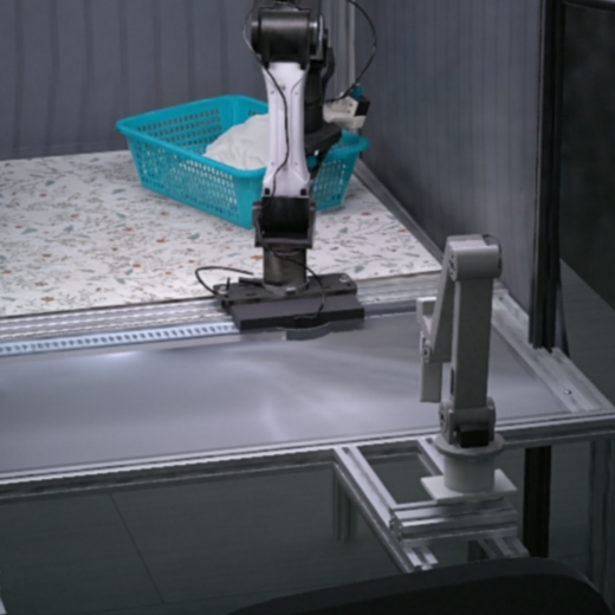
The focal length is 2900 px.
**The spot at pixel column 473, row 323 or the spot at pixel column 596, row 32: which one is nearer the camera?**
spot at pixel column 473, row 323

**the spot at pixel column 141, row 202 further than 9 meters from cam**
No

**At what distance from the camera does the teal plastic basket at column 246, row 188 appear? Use metres.**
4.38

